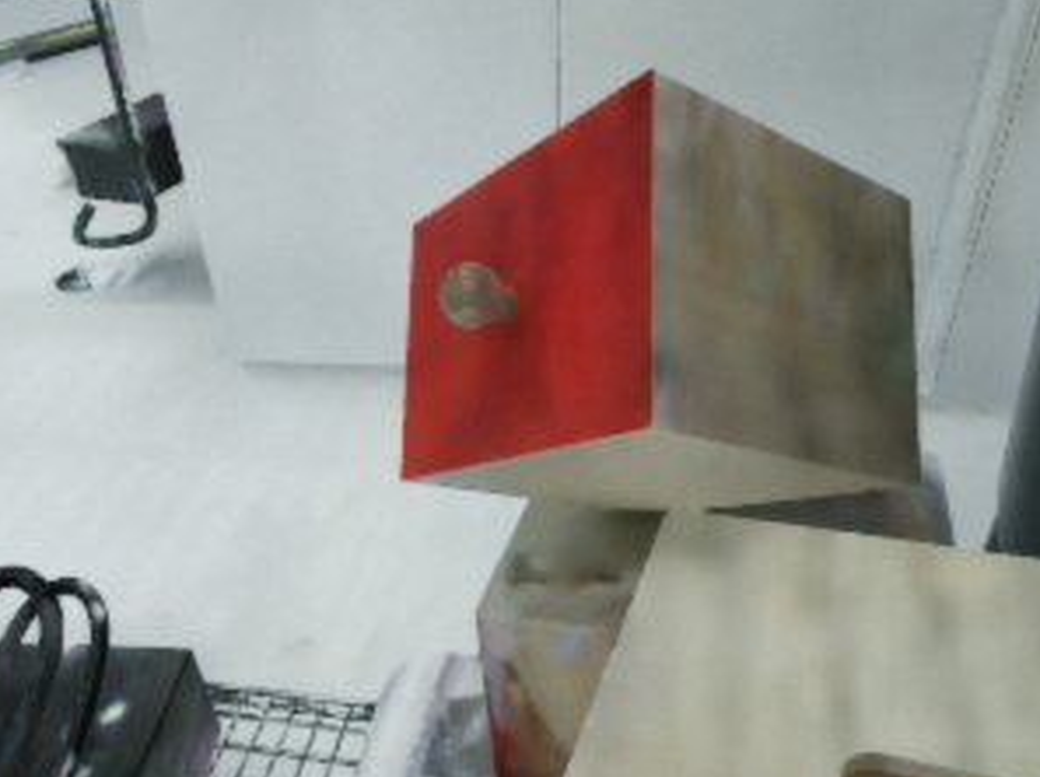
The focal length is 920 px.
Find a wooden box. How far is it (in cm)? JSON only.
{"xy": [761, 337], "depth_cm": 23.9}
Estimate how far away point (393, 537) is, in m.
0.97
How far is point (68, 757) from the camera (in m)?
0.44
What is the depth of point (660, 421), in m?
0.21
